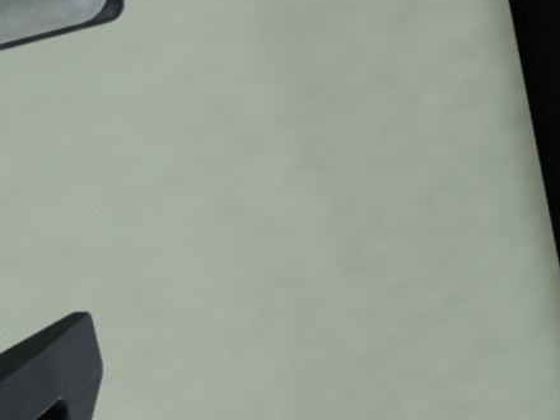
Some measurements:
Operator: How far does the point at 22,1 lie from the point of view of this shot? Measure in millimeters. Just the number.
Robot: 613
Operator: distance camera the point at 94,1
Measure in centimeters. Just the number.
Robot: 63.9
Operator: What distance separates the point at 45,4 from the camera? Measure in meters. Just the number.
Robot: 0.619
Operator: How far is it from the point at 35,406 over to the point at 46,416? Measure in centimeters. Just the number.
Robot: 1.2
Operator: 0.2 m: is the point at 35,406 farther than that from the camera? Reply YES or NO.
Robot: NO
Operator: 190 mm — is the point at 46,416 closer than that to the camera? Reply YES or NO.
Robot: YES
